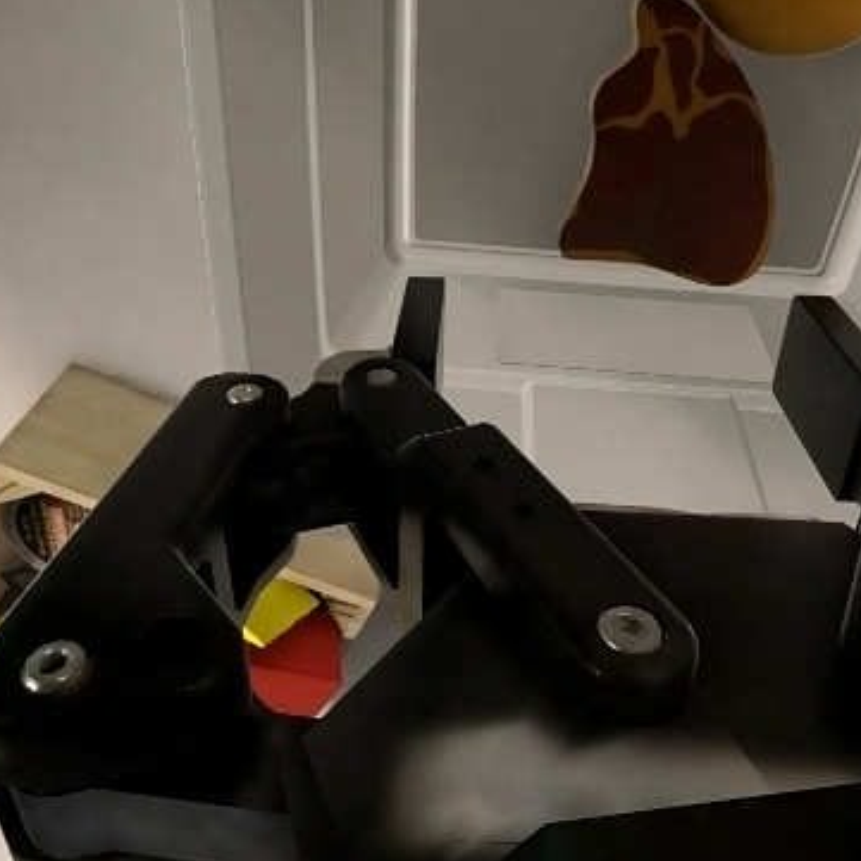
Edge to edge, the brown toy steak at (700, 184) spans 0.056 metres.
